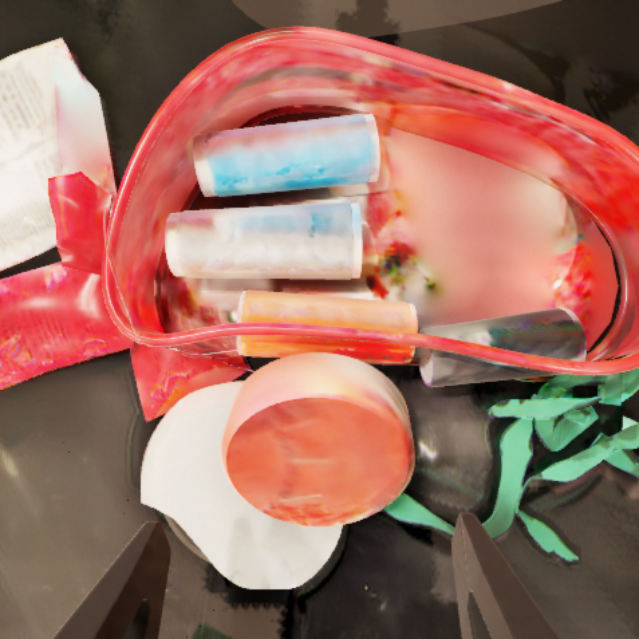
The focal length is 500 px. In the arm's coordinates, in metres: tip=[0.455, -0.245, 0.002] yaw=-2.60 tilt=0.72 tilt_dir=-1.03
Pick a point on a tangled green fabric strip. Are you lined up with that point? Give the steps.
Tangled green fabric strip: at (564, 410)
Going straight down, the gripper lands at: (313, 502)
Offset right in the image: about 0.079 m
Offset up in the image: about 0.023 m
Image right, in the arm's axes = (cos(yaw), sin(yaw)) = (cos(-2.60), sin(-2.60)) = (-0.857, -0.516)
Image up, in the arm's axes = (-sin(yaw), cos(yaw)) = (0.516, -0.857)
Move = offset right * image right + offset up * image up = 0.079 * (-0.857, -0.516) + 0.023 * (0.516, -0.857) = (-0.056, -0.060) m
New position = tip + move = (0.455, -0.245) + (-0.056, -0.060) = (0.399, -0.305) m
Distance to move = sqrt((-0.056)^2 + (-0.060)^2) = 0.082 m
Lined up (within 0.02 m)? 0.082 >= 0.02, so no
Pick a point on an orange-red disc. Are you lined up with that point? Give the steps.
Orange-red disc: at (310, 473)
Going straight down, the gripper lands at: (313, 502)
Offset right in the image: about -0.001 m
Offset up in the image: about 0.009 m
Image right, in the arm's axes = (cos(yaw), sin(yaw)) = (cos(-2.60), sin(-2.60)) = (-0.857, -0.516)
Image up, in the arm's axes = (-sin(yaw), cos(yaw)) = (0.516, -0.857)
Move = offset right * image right + offset up * image up = -0.001 * (-0.857, -0.516) + 0.009 * (0.516, -0.857) = (0.006, -0.007) m
New position = tip + move = (0.455, -0.245) + (0.006, -0.007) = (0.461, -0.252) m
Distance to move = sqrt(0.006^2 + (-0.007)^2) = 0.009 m
Lined up (within 0.02 m)? 0.009 < 0.02, so yes
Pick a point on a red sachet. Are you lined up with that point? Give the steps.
Red sachet: at (38, 328)
Going straight down, the gripper lands at: (313, 502)
Offset right in the image: about -0.092 m
Offset up in the image: about 0.049 m
Image right, in the arm's axes = (cos(yaw), sin(yaw)) = (cos(-2.60), sin(-2.60)) = (-0.857, -0.516)
Image up, in the arm's axes = (-sin(yaw), cos(yaw)) = (0.516, -0.857)
Move = offset right * image right + offset up * image up = -0.092 * (-0.857, -0.516) + 0.049 * (0.516, -0.857) = (0.104, 0.005) m
New position = tip + move = (0.455, -0.245) + (0.104, 0.005) = (0.559, -0.240) m
Distance to move = sqrt(0.104^2 + 0.005^2) = 0.104 m
Lined up (within 0.02 m)? 0.104 >= 0.02, so no
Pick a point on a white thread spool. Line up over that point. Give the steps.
White thread spool: at (324, 247)
Going straight down, the gripper lands at: (313, 502)
Offset right in the image: about 0.003 m
Offset up in the image: about 0.071 m
Image right, in the arm's axes = (cos(yaw), sin(yaw)) = (cos(-2.60), sin(-2.60)) = (-0.857, -0.516)
Image up, in the arm's axes = (-sin(yaw), cos(yaw)) = (0.516, -0.857)
Move = offset right * image right + offset up * image up = 0.003 * (-0.857, -0.516) + 0.071 * (0.516, -0.857) = (0.034, -0.062) m
New position = tip + move = (0.455, -0.245) + (0.034, -0.062) = (0.489, -0.307) m
Distance to move = sqrt(0.034^2 + (-0.062)^2) = 0.071 m
Lined up to begin with (within 0.02 m)? 0.071 >= 0.02, so no
